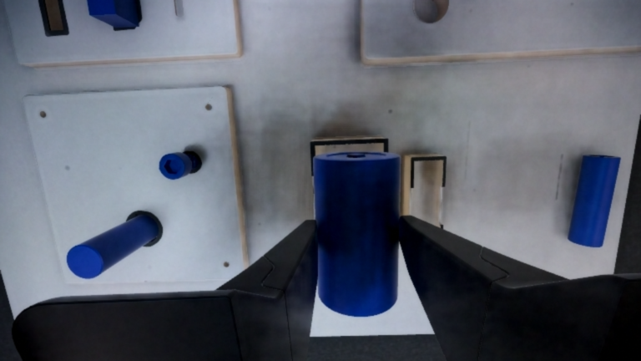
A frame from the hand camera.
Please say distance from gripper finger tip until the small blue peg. 98 mm
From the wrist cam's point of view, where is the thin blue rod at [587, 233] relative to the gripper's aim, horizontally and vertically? Right by 133 mm, then down by 24 mm
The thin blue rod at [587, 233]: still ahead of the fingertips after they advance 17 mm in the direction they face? Yes
